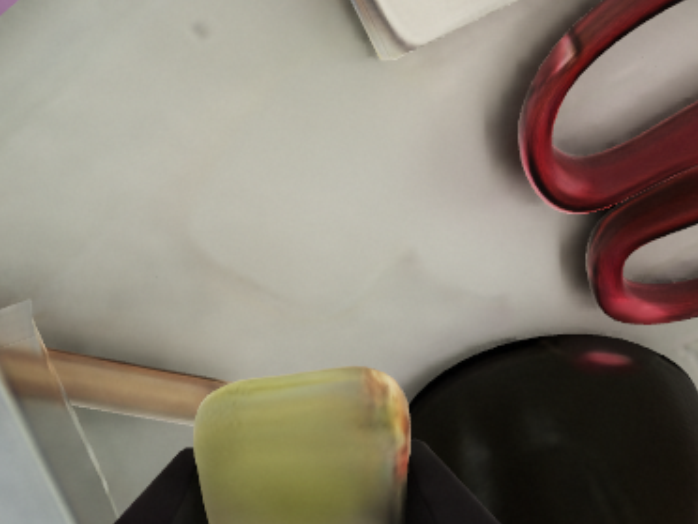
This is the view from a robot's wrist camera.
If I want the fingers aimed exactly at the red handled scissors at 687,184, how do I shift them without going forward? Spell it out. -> right seven centimetres; up two centimetres
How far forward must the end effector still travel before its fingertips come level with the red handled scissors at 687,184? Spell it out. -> five centimetres
